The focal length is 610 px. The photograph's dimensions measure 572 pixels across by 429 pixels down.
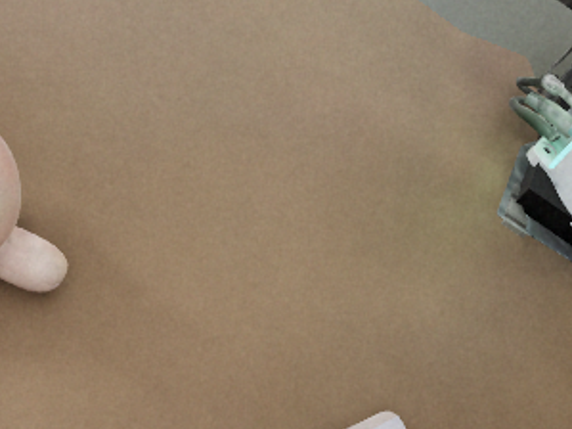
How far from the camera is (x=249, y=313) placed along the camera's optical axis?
36.4 centimetres

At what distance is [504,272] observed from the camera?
1.538 feet

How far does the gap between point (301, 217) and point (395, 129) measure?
0.521 ft

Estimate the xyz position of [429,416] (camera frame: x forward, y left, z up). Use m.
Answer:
(0.361, -0.087, -0.122)

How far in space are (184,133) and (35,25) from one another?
0.441 ft

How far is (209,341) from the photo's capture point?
34.2 centimetres

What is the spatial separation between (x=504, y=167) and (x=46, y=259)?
415 mm

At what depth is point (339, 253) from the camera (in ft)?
1.377

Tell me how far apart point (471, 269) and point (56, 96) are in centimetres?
32.0

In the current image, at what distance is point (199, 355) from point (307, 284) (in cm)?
8.9

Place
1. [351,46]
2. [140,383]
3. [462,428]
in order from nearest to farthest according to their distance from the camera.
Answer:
[140,383] → [462,428] → [351,46]

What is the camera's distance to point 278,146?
1.534 feet

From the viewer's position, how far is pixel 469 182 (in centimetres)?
52.8

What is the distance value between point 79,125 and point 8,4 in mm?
124

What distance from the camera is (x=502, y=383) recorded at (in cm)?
39.7

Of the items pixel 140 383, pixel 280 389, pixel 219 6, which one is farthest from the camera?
pixel 219 6

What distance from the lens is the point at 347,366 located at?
14.31 inches

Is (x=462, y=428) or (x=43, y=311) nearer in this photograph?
(x=43, y=311)

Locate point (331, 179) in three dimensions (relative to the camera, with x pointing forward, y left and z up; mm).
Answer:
(466, -35, 27)

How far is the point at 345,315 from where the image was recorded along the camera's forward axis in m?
0.388

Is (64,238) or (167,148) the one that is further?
(167,148)

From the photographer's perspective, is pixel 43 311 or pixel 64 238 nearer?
pixel 43 311

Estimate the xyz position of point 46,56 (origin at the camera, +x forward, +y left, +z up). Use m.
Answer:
(0.440, 0.166, 0.110)
